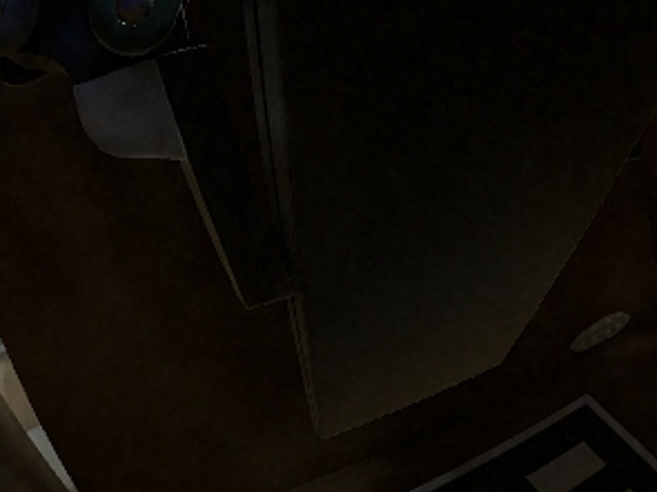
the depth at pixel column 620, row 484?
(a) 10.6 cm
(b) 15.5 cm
a

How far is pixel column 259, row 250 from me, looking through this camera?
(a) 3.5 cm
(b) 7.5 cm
b

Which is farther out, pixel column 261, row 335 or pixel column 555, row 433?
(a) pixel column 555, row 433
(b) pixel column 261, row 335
b

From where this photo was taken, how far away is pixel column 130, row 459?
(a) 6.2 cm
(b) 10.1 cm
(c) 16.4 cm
c

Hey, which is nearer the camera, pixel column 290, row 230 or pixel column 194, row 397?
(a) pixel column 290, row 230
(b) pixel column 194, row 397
a

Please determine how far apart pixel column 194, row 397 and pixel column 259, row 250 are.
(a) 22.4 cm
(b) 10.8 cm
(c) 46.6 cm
b

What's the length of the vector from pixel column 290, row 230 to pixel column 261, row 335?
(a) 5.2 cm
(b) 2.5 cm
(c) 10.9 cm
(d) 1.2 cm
c

